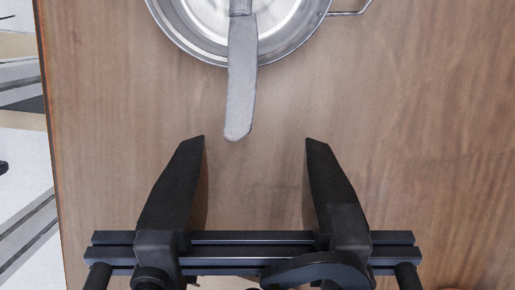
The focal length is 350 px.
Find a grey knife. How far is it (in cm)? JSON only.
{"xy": [237, 109], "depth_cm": 18.0}
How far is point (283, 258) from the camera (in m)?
0.103
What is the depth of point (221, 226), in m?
0.251
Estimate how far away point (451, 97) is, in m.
0.219
